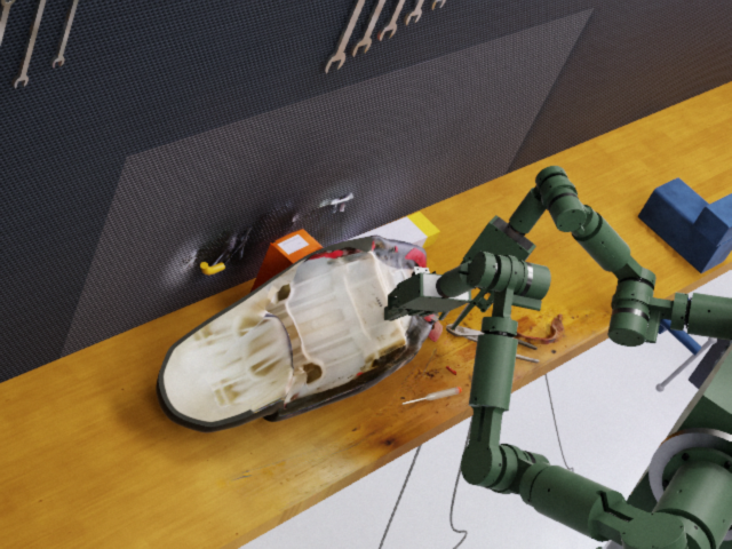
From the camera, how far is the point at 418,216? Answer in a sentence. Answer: The depth is 3.26m.
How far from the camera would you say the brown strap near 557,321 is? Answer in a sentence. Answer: That's 3.22m.
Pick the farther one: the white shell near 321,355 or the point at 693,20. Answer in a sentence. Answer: It's the point at 693,20.
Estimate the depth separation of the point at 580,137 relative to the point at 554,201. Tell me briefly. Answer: Looks like 0.89m.
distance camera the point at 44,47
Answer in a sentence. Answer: It's 2.11m away.
